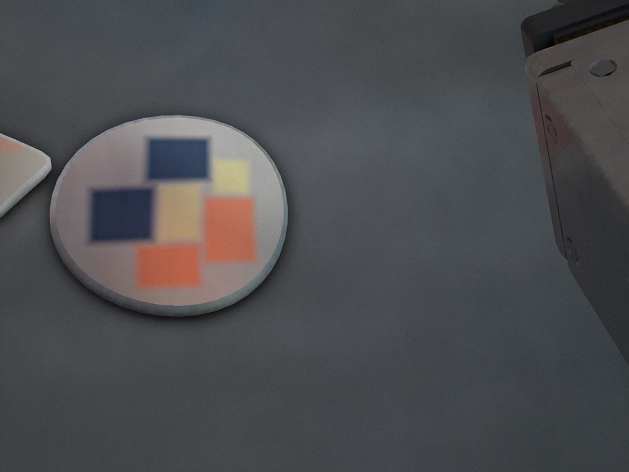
Prompt: At what distance from the camera does the surface at (65, 226) appear, in centimetres?
Response: 48 cm.

Prompt: At what distance from the camera does the surface at (169, 199) appear, in centimetres?
Response: 49 cm.

Prompt: At what distance from the camera does the surface at (596, 55) appear, in centimetres?
Response: 28 cm.

Prompt: At what distance from the camera does the surface at (116, 288) appear, in centimetres?
Response: 48 cm.

